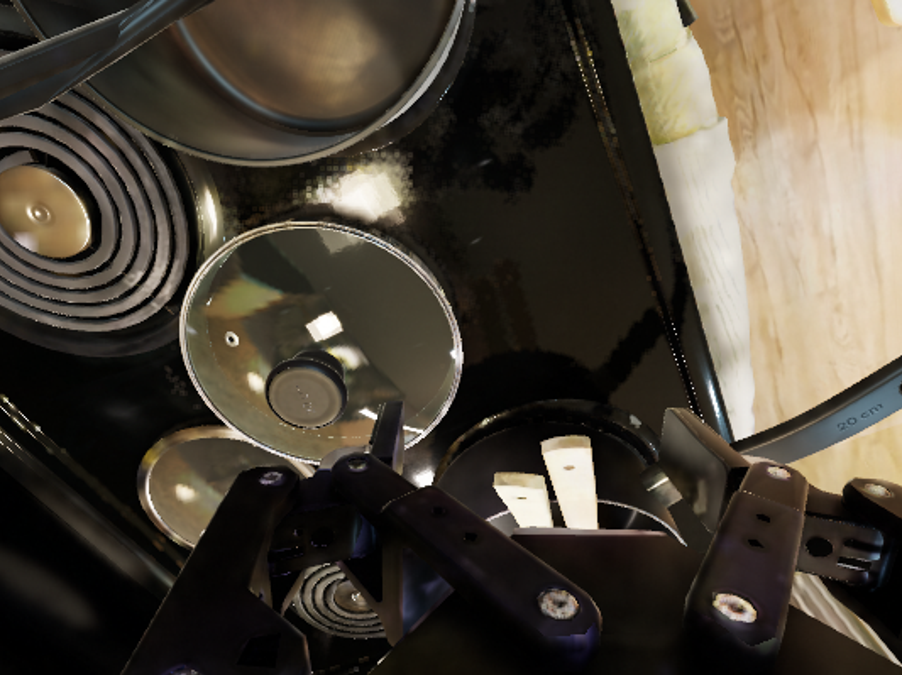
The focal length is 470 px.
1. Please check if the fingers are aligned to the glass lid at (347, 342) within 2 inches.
No
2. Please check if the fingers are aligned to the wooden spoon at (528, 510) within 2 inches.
No
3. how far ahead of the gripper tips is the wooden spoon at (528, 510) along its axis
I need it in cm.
9.2 centimetres
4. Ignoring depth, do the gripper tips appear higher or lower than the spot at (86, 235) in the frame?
Lower
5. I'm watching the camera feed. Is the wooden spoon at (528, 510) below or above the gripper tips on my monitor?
Below
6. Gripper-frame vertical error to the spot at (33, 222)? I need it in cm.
Up by 6.1 centimetres
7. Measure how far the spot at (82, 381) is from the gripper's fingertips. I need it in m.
0.404 metres
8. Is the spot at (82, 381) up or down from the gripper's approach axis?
Down
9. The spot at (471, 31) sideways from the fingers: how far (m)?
Left by 0.014 metres
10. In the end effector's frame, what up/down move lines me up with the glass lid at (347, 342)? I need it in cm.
Down by 1.8 centimetres
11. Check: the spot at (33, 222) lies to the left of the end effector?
Yes
